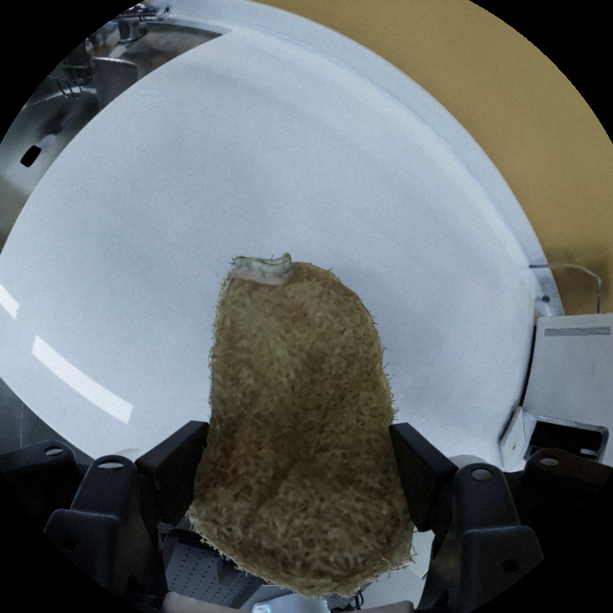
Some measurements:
Depth reading at the spot at pixel (400, 177)?
[a] 10 cm [b] 39 cm [c] 25 cm [d] 16 cm
Answer:
c
Do you think the spot at pixel (231, 148) or the spot at pixel (260, 401) is closer to the camera?
[a] the spot at pixel (260, 401) [b] the spot at pixel (231, 148)
Answer:
a
How far back from the lens is the spot at pixel (289, 199)?
[a] 20 cm [b] 60 cm [c] 35 cm
Answer:
a
What depth would a depth sensor at the camera report for the spot at pixel (92, 422)?
[a] 20 cm [b] 52 cm [c] 32 cm [d] 13 cm
Answer:
d
The spot at pixel (280, 235) or the spot at pixel (265, 446): which one is nearer the camera?
[a] the spot at pixel (265, 446) [b] the spot at pixel (280, 235)
Answer:
a
